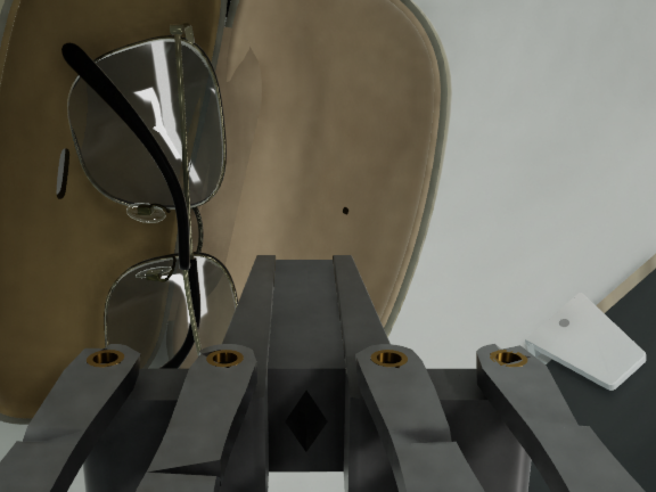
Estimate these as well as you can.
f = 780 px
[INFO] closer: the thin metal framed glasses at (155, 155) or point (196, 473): point (196, 473)
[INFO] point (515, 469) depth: 128 mm
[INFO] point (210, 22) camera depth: 237 mm
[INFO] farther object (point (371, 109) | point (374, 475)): point (371, 109)
